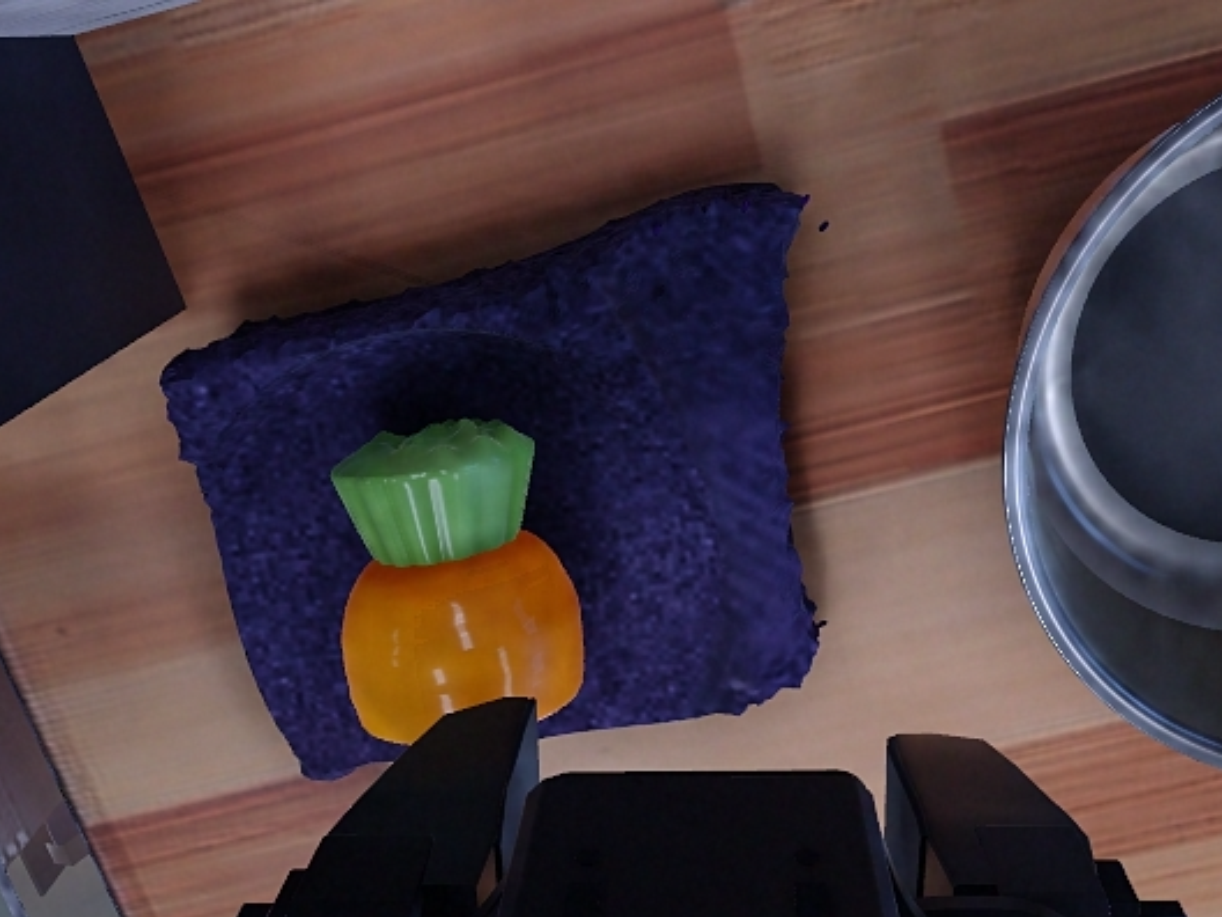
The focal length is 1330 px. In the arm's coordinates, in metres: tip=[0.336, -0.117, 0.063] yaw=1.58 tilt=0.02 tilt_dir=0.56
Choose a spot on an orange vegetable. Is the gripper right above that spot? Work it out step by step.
Orange vegetable: pixel (440, 603)
Going straight down, the gripper lands at: (705, 594)
Offset right in the image ≈ -0.039 m
Offset up in the image ≈ 0.014 m
Image right, in the arm's axes = (cos(yaw), sin(yaw)) = (cos(1.58), sin(1.58)) = (-0.009, 1.000)
Image up, in the arm's axes = (-sin(yaw), cos(yaw)) = (-1.000, -0.009)
Move = offset right · image right + offset up · image up = -0.039 · (-0.009, 1.000) + 0.014 · (-1.000, -0.009) = (-0.014, -0.039) m
New position = tip + move = (0.336, -0.117) + (-0.014, -0.039) = (0.322, -0.156) m
Distance to move = √((-0.014)² + (-0.039)²) = 0.041 m
Lined up (within 0.02 m)? 0.041 ≥ 0.02, so no
